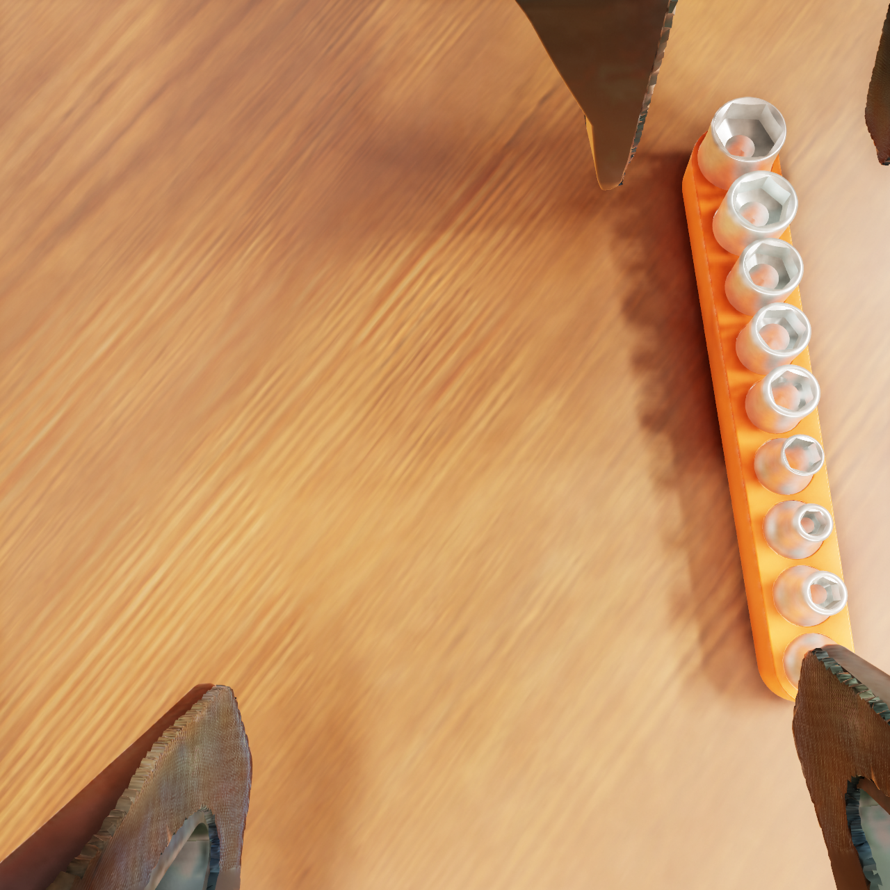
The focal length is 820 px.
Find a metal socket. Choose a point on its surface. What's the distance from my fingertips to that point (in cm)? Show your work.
Where the fingertips would meet: pixel (514, 705), depth: about 9.8 cm
Metal socket: pixel (728, 144), depth: about 17.8 cm
Forward = object depth - fingertip depth = 17.8 - 9.8 = 8.0 cm
Right of the fingertips: about 5.3 cm
Down from the fingertips: about -9.7 cm
Total distance = sqrt(forward^2 + right^2 + down^2) = sqrt(8.0^2 + 5.3^2 + (-9.7)^2) = 13.6 cm
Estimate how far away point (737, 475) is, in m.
0.167
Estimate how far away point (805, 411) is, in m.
0.154
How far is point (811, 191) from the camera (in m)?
0.188
